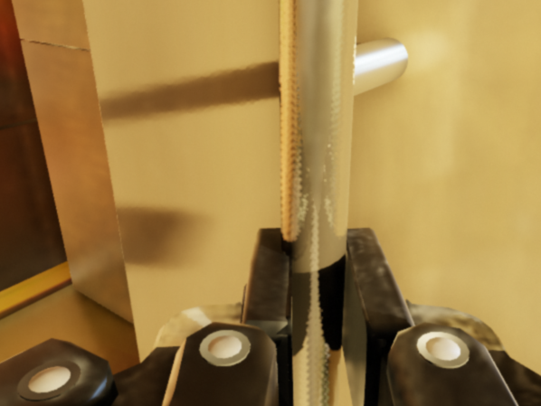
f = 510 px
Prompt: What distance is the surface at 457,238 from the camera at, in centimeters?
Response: 10.0 centimeters.

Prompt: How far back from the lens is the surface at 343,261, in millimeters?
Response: 90 millimeters.

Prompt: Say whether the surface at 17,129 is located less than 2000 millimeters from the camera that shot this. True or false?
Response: True.

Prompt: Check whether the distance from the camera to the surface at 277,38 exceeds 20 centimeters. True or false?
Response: False.

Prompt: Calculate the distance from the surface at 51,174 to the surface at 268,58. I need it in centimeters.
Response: 76.1 centimeters.

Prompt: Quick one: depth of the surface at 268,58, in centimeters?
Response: 11.4 centimeters.

